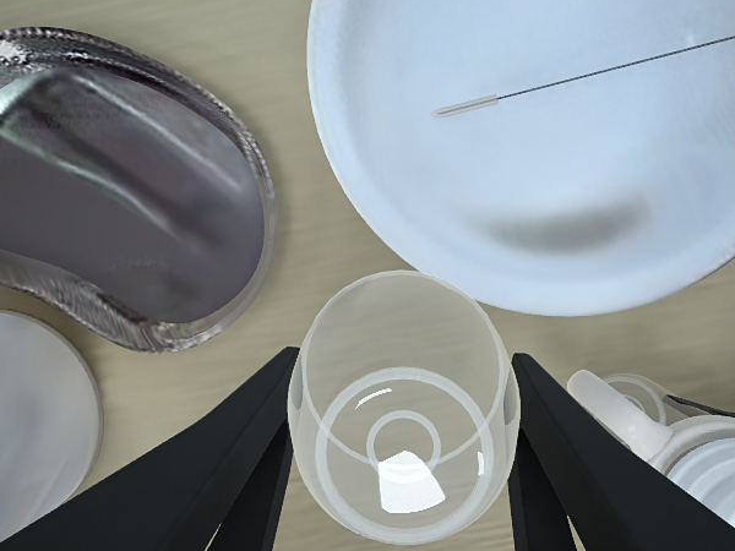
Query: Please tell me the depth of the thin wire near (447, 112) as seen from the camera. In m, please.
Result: approx. 0.253 meters
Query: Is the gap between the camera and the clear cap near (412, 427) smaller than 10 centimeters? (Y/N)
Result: Y
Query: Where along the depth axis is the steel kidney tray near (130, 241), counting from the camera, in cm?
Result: approx. 27.6 centimeters
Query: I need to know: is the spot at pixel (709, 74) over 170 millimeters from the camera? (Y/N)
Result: Y
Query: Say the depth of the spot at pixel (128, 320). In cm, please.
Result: approx. 27.4 centimeters
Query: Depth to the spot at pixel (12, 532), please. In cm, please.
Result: approx. 22.6 centimeters
